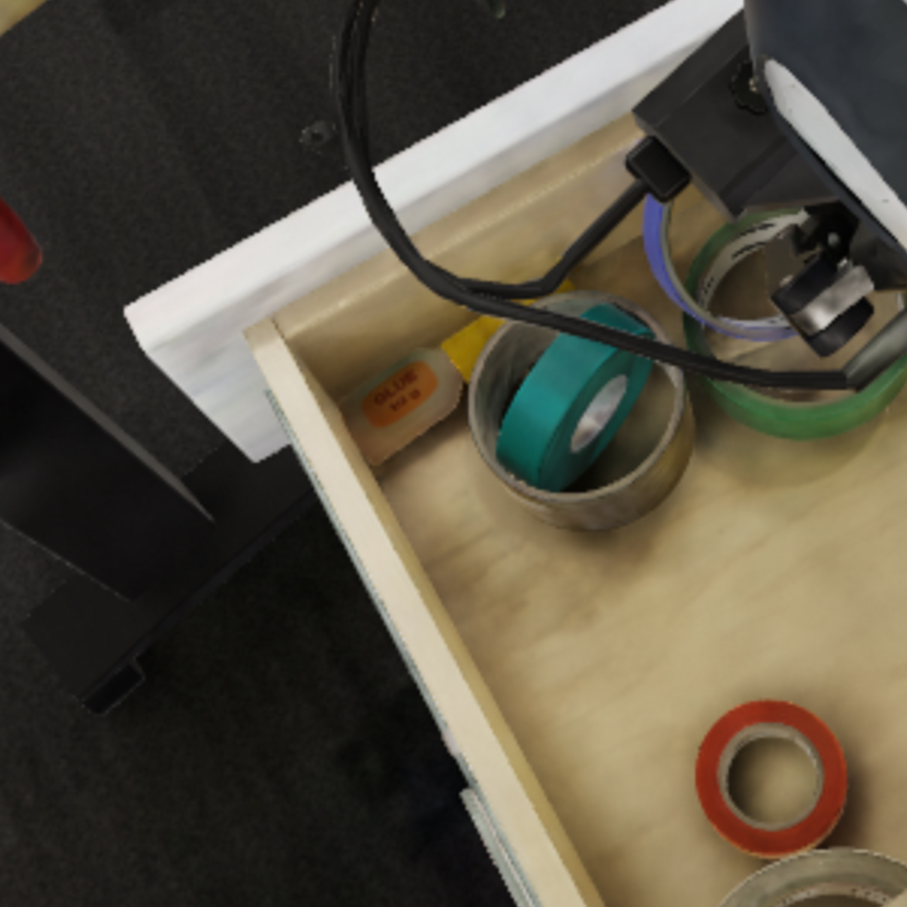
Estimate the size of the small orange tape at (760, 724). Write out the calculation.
Physical size ≈ 5.3 cm
Edge pixels: (770, 699), (770, 857)
Size in pixels = 857 - 699 = 158 px
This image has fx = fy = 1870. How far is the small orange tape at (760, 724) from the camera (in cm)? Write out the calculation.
Distance from the camera = focal length · physical size / size in pixels = 1870 · 5.3 / 158 = 62.7 cm
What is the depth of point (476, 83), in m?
1.622
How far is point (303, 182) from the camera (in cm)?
160.1
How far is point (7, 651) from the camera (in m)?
1.462
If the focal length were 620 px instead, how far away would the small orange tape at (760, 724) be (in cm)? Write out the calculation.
Distance from the camera = focal length · physical size / size in pixels = 620 · 5.3 / 158 = 20.8 cm
